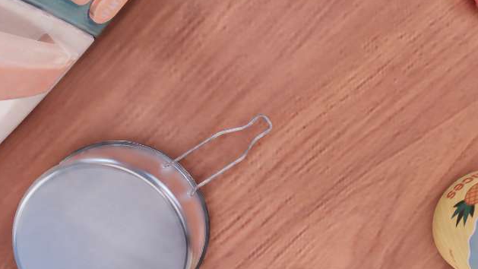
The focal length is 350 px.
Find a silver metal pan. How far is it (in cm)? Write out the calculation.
Position in the image: (106, 265)
Endpoints: (60, 162), (209, 240)
Size in pixels = √((209 − 60)² + (240 − 162)²) = 168 px
Actual size ≈ 8.7 cm
Distance from the camera = focal length × actual size ÷ size in pixels = 350 × 8.7 ÷ 168 = 18.1 cm
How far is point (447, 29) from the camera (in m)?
0.195
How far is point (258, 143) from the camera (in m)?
0.200
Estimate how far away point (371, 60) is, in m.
0.196
